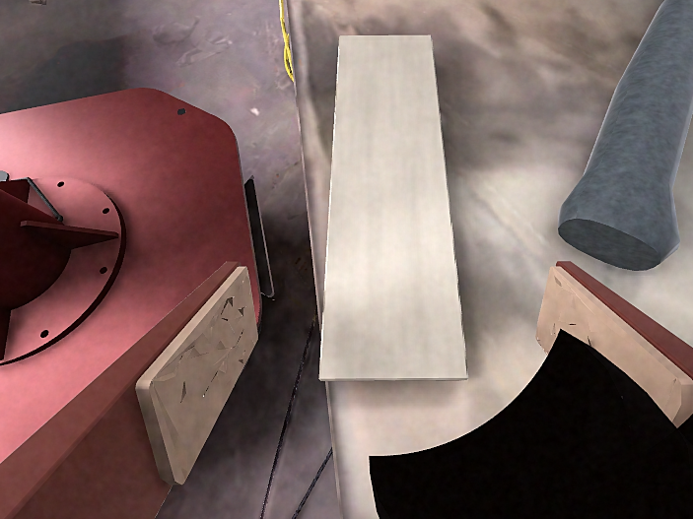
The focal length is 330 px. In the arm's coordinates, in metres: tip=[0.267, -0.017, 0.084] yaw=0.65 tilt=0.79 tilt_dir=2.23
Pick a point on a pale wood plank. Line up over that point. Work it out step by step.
Pale wood plank: at (399, 227)
Where the gripper would land: (394, 318)
Gap right in the image: about 0.003 m
Gap up in the image: about 0.032 m
Image right, in the arm's axes = (cos(yaw), sin(yaw)) = (cos(0.65), sin(0.65)) = (0.796, 0.605)
Image up, in the arm's axes = (-sin(yaw), cos(yaw)) = (-0.605, 0.796)
Move = gap right * image right + gap up * image up = 0.003 * (0.796, 0.605) + 0.032 * (-0.605, 0.796) = (-0.017, 0.027) m
Goal = tip + move = (0.267, -0.017) + (-0.017, 0.027) = (0.250, 0.010) m
Distance to move = sqrt((-0.017)^2 + 0.027^2) = 0.032 m
Lined up before the move (within 0.02 m)? 0.032 >= 0.02, so no
